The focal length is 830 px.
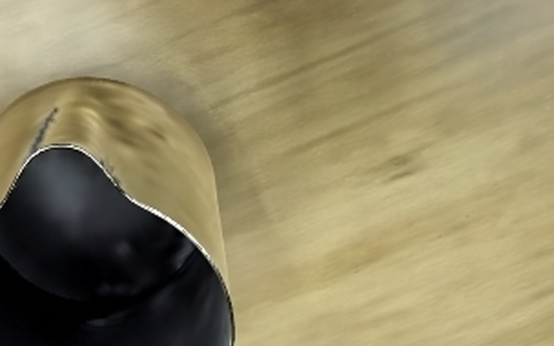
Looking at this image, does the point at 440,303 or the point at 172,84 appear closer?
the point at 172,84

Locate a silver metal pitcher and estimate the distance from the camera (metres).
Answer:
(19, 275), 0.259 metres

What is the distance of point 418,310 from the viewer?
0.286m

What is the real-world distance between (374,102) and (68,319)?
116mm

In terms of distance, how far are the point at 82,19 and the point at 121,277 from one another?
83mm

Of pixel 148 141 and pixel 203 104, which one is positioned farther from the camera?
pixel 203 104

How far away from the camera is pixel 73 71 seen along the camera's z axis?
0.795 feet

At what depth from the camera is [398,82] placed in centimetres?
25.8

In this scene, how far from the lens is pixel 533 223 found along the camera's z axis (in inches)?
11.07

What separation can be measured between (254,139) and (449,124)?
6.2 centimetres

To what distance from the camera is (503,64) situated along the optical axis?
10.30 inches

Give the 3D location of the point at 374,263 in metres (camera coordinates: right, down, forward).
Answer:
(0.032, 0.030, 0.278)

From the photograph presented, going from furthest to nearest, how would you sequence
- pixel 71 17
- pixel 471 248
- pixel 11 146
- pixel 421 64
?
1. pixel 471 248
2. pixel 421 64
3. pixel 71 17
4. pixel 11 146

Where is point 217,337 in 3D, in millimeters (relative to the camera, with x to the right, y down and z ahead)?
(-14, 40, 200)

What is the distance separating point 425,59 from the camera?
25.7 cm

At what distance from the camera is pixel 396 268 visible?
0.917 feet

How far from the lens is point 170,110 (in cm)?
24.4

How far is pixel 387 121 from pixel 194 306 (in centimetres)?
8.5
